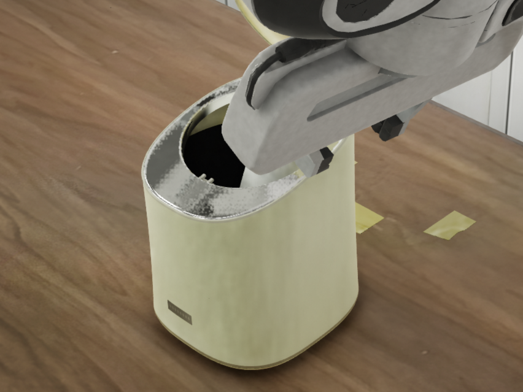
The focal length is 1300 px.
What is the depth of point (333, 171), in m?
0.870
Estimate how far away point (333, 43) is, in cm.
68.8
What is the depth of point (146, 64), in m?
1.274
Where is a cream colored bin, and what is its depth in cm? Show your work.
Position in the image: (245, 277)
Edges: (148, 225), (355, 219)
Apparent span = sqrt((355 - 148)^2 + (225 - 219)^2) = 207 px
Actual span: about 14.4 cm
Distance = focal length * actual span / apparent span = 1300 * 14.4 / 207 = 90.4 cm
